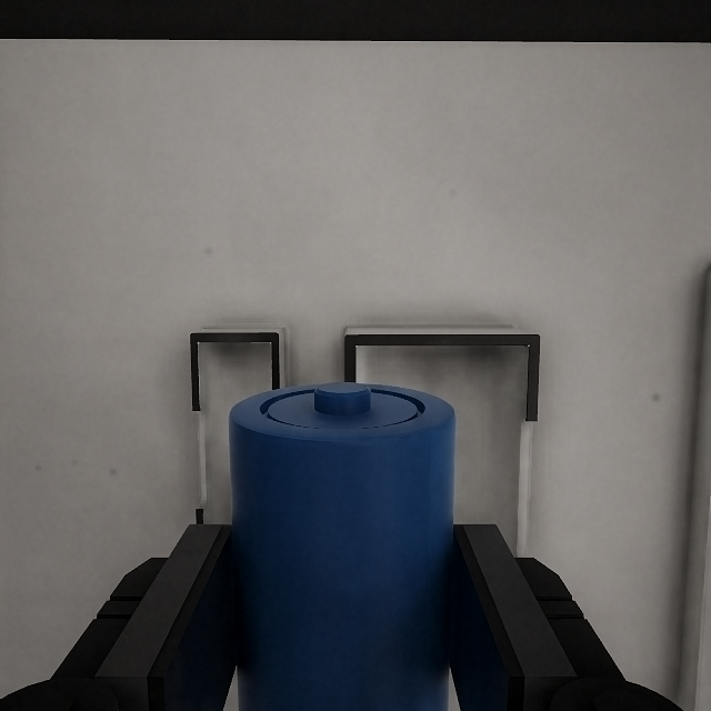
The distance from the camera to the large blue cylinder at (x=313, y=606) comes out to 80 mm.
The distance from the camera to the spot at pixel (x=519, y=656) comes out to 63 mm.
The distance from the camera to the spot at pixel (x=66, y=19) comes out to 140 mm.
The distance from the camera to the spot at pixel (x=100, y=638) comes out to 72 mm.
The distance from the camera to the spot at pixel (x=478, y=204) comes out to 141 mm.
